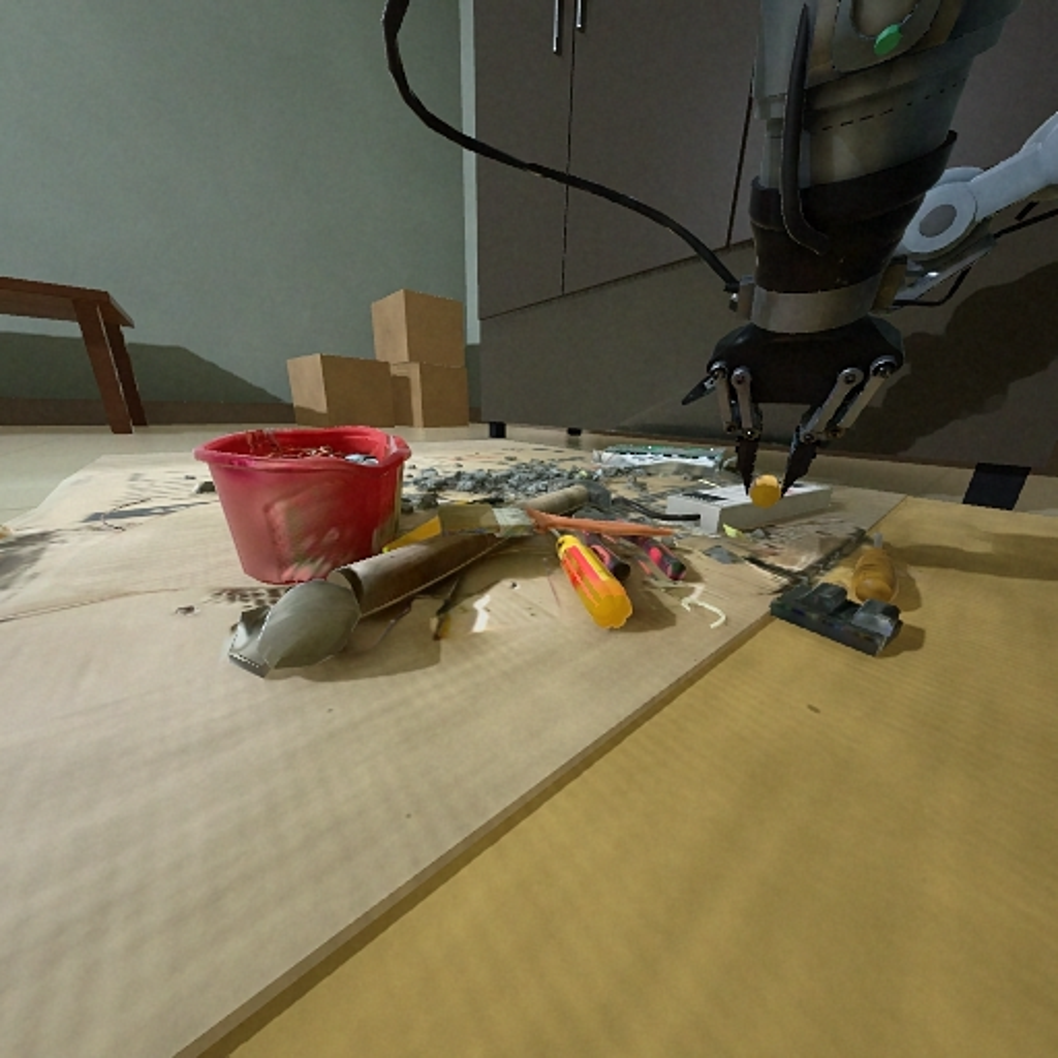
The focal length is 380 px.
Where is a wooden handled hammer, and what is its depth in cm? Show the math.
Location: (445, 554)
Edges: (412, 543), (426, 584)
Size in the image = √((426 − 412)² + (584 − 543)²) = 43 px
True size ≈ 2.7 cm
Distance from the camera = focal length × true size ÷ size in the image = 380 × 2.7 ÷ 43 = 23.9 cm
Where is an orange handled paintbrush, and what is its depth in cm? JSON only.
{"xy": [521, 521], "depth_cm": 28.1}
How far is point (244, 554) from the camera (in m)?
0.24
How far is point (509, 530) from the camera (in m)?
0.27
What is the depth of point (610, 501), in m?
0.47
